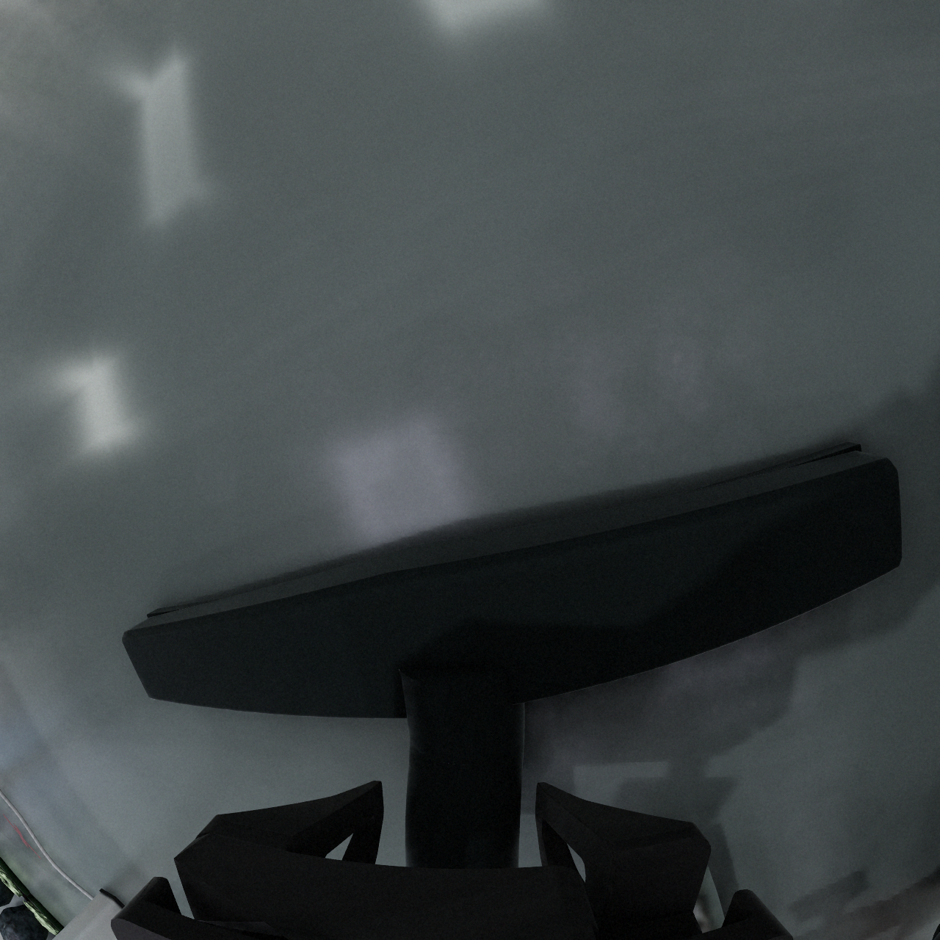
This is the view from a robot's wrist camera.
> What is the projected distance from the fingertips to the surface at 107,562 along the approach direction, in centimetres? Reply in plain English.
In the pointing direction, the distance still to close between the jaws and the surface at 107,562 is 4.4 centimetres.
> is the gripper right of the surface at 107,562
yes
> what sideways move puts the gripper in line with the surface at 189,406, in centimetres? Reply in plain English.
To be in line with the surface at 189,406, the fingertips should slide 10.2 centimetres to the left.
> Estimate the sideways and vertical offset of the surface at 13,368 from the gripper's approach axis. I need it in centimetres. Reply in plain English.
Aligning the claw with the surface at 13,368 in gripper coordinates takes 27.0 centimetres to the left and 17.5 centimetres up.
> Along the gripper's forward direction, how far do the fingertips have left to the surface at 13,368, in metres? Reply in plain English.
In the pointing direction, the distance still to close between the jaws and the surface at 13,368 is 0.035 metres.
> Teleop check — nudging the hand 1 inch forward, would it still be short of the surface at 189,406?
no
